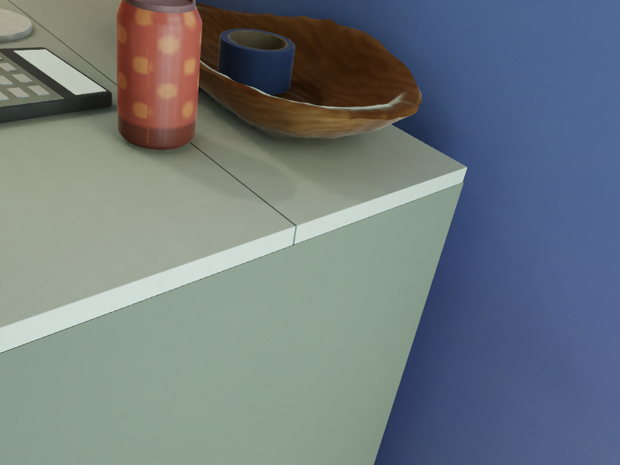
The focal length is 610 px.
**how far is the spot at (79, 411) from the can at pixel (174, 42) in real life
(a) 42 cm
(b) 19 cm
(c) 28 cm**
c

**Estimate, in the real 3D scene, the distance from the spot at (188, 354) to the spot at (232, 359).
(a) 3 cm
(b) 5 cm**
b

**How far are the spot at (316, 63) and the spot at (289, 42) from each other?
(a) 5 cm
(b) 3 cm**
a

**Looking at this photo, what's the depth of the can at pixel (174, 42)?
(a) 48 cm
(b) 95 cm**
a

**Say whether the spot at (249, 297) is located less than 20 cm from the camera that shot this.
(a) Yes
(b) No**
b

